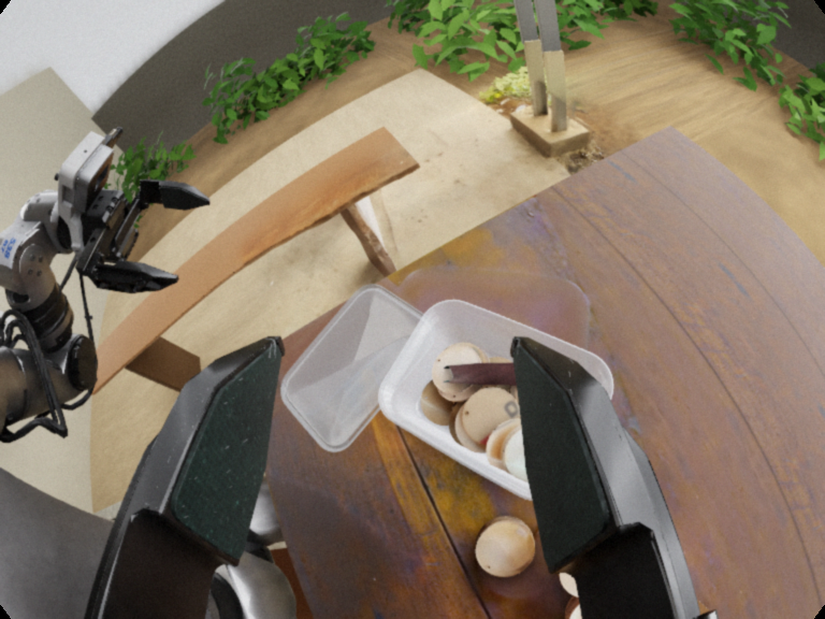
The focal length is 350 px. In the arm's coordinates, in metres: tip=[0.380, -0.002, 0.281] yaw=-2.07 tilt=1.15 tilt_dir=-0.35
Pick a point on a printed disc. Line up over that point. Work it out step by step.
Printed disc: pixel (480, 412)
Spot straight below the gripper: (491, 439)
Gap right in the picture ≈ -0.008 m
Gap up in the picture ≈ 0.024 m
Picture right, in the arm's axes = (cos(yaw), sin(yaw)) = (cos(-2.07), sin(-2.07)) = (-0.479, -0.878)
Picture up, in the arm's axes = (-sin(yaw), cos(yaw)) = (0.878, -0.479)
Move = gap right * picture right + gap up * picture up = -0.008 * (-0.479, -0.878) + 0.024 * (0.878, -0.479) = (0.025, -0.004) m
New position = tip + move = (0.380, -0.002) + (0.025, -0.004) = (0.405, -0.006) m
Distance to move = sqrt(0.025^2 + (-0.004)^2) = 0.025 m
Lined up before moving (within 0.02 m)? 0.025 >= 0.02, so no
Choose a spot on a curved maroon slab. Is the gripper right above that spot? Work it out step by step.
Curved maroon slab: pixel (482, 375)
Spot straight below the gripper: (491, 439)
Gap right in the picture ≈ -0.004 m
Gap up in the picture ≈ 0.056 m
Picture right, in the arm's axes = (cos(yaw), sin(yaw)) = (cos(-2.07), sin(-2.07)) = (-0.479, -0.878)
Picture up, in the arm's axes = (-sin(yaw), cos(yaw)) = (0.878, -0.479)
Move = gap right * picture right + gap up * picture up = -0.004 * (-0.479, -0.878) + 0.056 * (0.878, -0.479) = (0.051, -0.023) m
New position = tip + move = (0.380, -0.002) + (0.051, -0.023) = (0.431, -0.025) m
Distance to move = sqrt(0.051^2 + (-0.023)^2) = 0.056 m
Lined up (within 0.02 m)? 0.056 >= 0.02, so no
